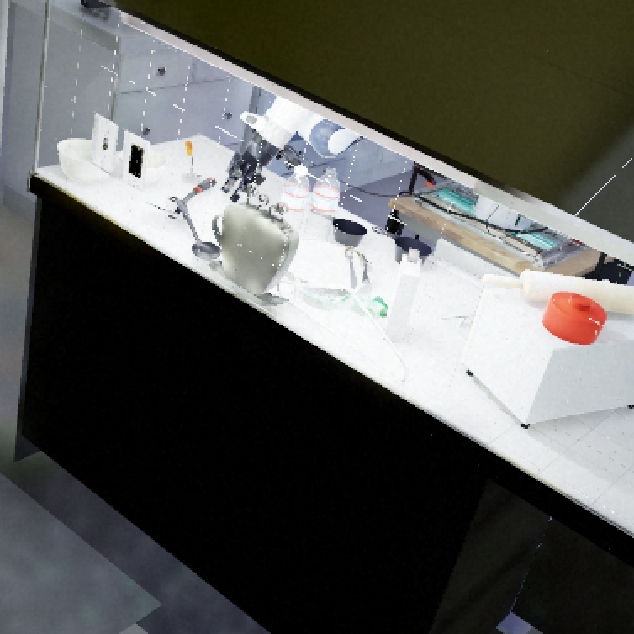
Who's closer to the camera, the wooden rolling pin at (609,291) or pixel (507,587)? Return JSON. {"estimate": "wooden rolling pin at (609,291)"}
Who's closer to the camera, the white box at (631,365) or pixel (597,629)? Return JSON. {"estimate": "white box at (631,365)"}
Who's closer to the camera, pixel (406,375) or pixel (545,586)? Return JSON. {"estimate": "pixel (406,375)"}
